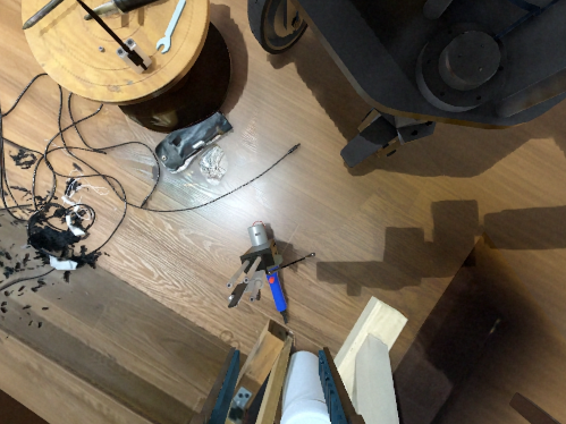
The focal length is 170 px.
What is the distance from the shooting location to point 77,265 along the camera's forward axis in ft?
1.570

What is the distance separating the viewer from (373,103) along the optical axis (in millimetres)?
209

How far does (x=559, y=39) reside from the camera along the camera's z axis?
0.654ft

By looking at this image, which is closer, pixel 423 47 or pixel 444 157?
pixel 423 47

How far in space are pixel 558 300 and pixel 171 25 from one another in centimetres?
109.3

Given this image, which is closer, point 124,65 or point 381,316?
point 124,65

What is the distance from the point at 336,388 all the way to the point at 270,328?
0.399 meters

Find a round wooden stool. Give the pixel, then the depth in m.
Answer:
[172,93], 0.468 m

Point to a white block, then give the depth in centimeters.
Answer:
(127, 52), 29.0 centimeters

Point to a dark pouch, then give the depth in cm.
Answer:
(182, 154), 46.0 cm

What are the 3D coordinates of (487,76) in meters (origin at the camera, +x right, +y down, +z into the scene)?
(0.212, -0.140, 0.182)

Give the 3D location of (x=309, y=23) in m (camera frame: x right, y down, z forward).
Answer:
(0.032, -0.227, 0.212)

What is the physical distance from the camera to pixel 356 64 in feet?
0.670

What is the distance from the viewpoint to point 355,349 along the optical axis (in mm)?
428

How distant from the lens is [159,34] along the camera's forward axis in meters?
0.327

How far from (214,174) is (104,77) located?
0.835 feet

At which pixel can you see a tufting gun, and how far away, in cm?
(268, 263), 33.6 cm

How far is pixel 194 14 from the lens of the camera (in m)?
0.326

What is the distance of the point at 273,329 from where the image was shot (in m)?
0.439

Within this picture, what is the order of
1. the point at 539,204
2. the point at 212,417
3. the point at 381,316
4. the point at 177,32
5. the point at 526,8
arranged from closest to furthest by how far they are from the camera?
the point at 212,417, the point at 526,8, the point at 177,32, the point at 381,316, the point at 539,204

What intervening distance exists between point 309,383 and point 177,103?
74.6cm
